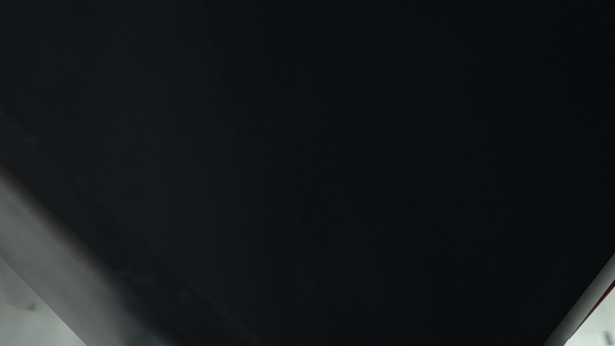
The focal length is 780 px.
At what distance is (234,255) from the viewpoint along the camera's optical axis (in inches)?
2.89

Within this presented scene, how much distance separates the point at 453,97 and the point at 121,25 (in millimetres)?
38

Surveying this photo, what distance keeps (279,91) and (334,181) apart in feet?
0.04

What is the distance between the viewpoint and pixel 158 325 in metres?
0.07

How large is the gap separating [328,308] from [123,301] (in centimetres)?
2.0

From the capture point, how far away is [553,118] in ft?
0.27

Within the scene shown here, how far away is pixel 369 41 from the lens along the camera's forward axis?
0.284ft

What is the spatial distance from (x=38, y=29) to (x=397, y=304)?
51 mm

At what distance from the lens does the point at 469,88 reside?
0.08 metres

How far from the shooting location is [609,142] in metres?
0.08

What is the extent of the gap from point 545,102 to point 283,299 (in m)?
0.04

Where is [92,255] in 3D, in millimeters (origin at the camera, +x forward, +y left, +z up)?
(76, 21, -8)

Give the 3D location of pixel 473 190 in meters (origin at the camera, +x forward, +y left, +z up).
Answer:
(0.077, -0.016, -0.002)

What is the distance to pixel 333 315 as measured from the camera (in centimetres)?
7.0

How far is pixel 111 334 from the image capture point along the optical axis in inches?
4.39

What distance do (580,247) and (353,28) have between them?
0.03 m

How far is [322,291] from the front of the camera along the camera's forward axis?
7.2 centimetres

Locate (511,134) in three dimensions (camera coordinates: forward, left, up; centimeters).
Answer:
(8.0, -2.1, 0.4)
